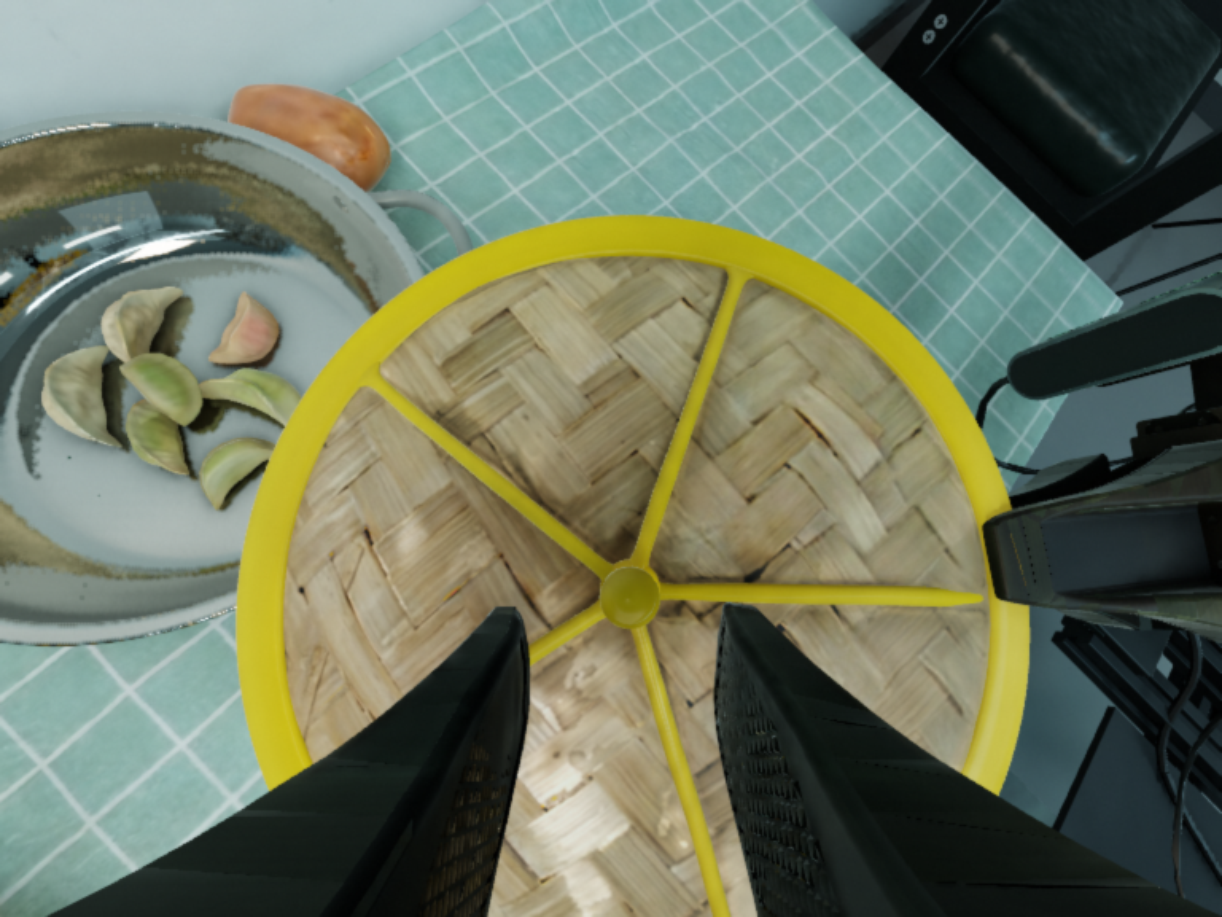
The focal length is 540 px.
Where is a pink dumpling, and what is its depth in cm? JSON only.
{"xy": [234, 347], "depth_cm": 32.5}
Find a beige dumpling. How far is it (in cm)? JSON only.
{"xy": [140, 309], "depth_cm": 31.4}
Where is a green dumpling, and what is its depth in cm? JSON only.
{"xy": [249, 382], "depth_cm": 30.5}
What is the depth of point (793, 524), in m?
0.135
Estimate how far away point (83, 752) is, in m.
0.275
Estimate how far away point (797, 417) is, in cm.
14.3
